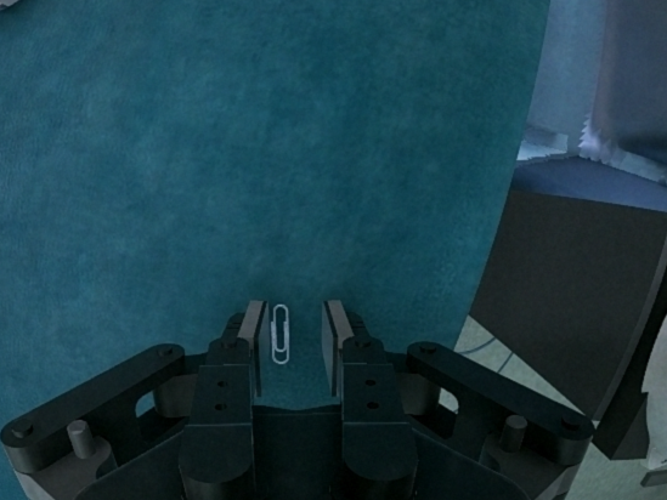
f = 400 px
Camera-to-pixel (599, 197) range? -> around 46.9 cm
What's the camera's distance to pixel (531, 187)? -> around 53.4 cm
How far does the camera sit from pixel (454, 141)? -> around 16.3 cm
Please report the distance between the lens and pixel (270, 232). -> around 16.2 cm
